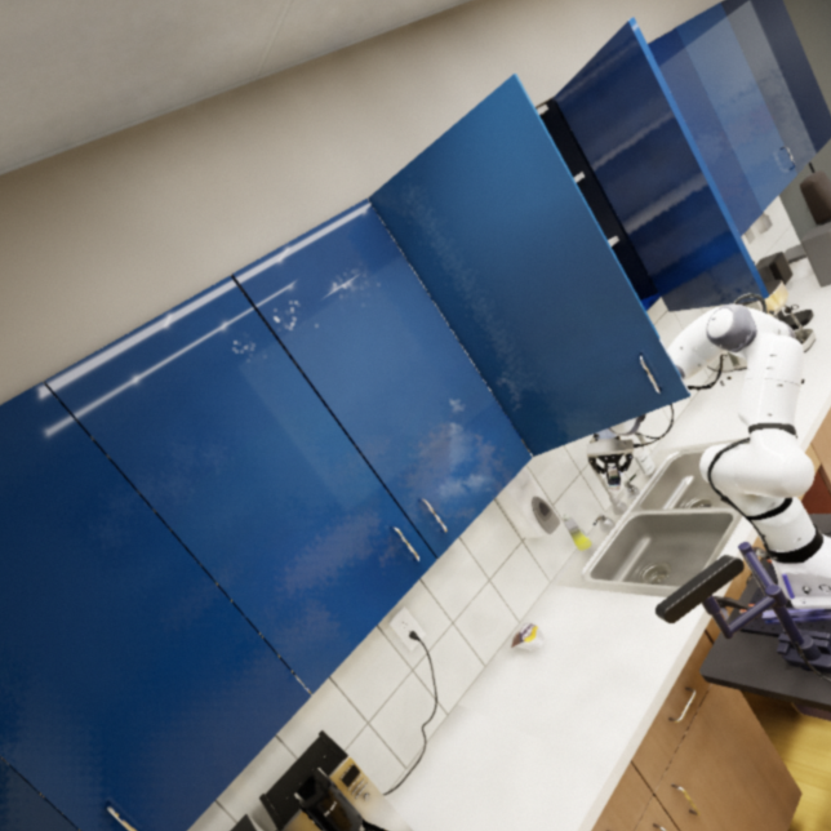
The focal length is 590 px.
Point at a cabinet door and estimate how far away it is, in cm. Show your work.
Pixel: (650, 140)
Endpoints: (593, 56), (714, 305)
Size in the image = √((714 − 593)² + (305 − 56)²) = 277 px
Real size ≈ 83.0 cm
Depth = focal length × real size / size in the image = 590 × 83.0 / 277 = 176.8 cm
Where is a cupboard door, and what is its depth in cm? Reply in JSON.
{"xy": [89, 629], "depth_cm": 109.2}
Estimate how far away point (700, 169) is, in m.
1.619
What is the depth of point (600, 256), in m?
1.368
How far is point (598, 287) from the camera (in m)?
1.405
